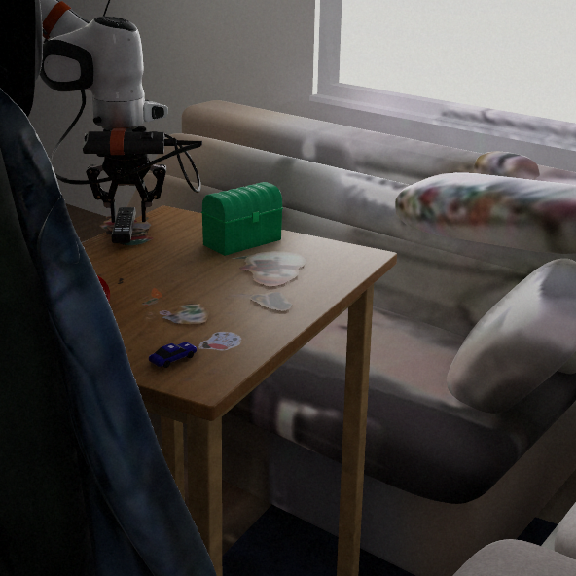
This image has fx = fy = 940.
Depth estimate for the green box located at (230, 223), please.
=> about 1.60 meters
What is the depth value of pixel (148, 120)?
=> about 1.64 meters
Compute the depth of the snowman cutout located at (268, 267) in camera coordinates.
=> about 1.57 meters
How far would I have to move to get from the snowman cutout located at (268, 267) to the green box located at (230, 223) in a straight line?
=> about 0.10 meters
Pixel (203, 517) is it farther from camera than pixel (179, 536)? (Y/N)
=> Y
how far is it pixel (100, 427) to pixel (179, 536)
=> about 0.14 meters
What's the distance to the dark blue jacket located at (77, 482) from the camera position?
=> about 1.06 meters
